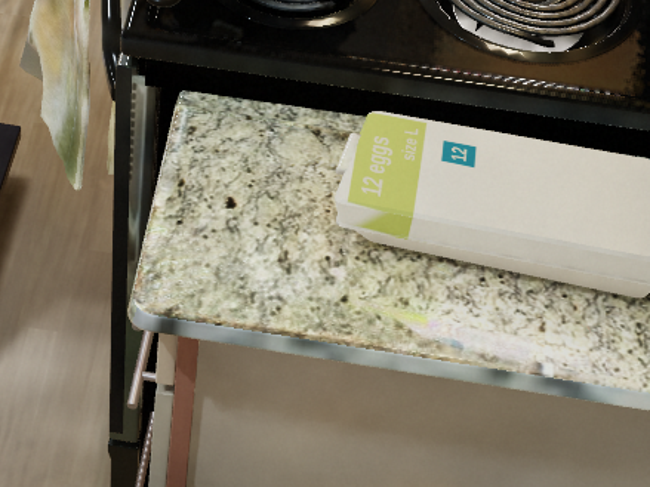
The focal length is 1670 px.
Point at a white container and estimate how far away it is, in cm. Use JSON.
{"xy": [542, 207], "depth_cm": 146.0}
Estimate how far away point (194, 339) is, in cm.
150.6
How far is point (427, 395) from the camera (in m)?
1.520
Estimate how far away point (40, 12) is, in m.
1.969
